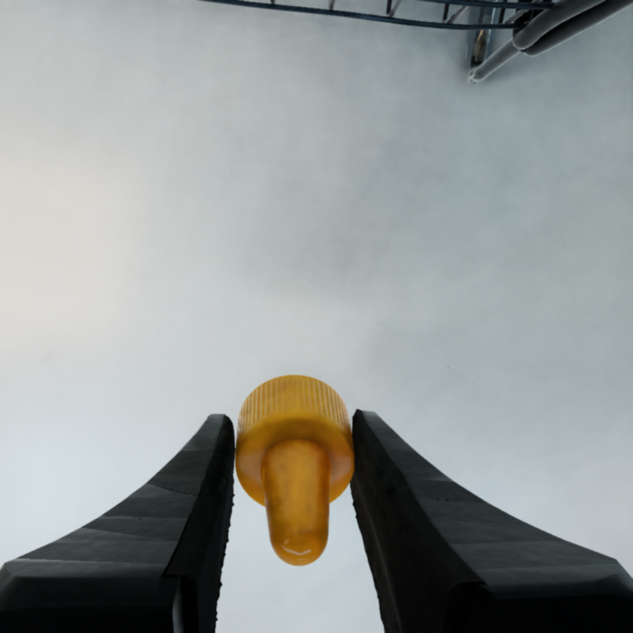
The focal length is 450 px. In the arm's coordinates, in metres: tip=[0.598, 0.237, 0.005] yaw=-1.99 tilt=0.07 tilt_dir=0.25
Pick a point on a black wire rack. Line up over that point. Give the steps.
Black wire rack: pixel (530, 15)
Where the gripper would land: (295, 364)
Gap right in the picture ≈ 0.052 m
Gap up in the picture ≈ 0.101 m
Picture right, in the arm's axes = (cos(yaw), sin(yaw)) = (cos(-1.99), sin(-1.99)) = (-0.407, -0.913)
Picture up, in the arm's axes = (-sin(yaw), cos(yaw)) = (0.913, -0.407)
Move = gap right × picture right + gap up × picture up = 0.052 × (-0.407, -0.913) + 0.101 × (0.913, -0.407) = (0.071, -0.089) m
Target = tip + move = (0.598, 0.237) + (0.071, -0.089) = (0.669, 0.148) m
Distance to move = √(0.071² + (-0.089)²) = 0.114 m
Lined up already (within 0.02 m)? 0.114 ≥ 0.02, so no
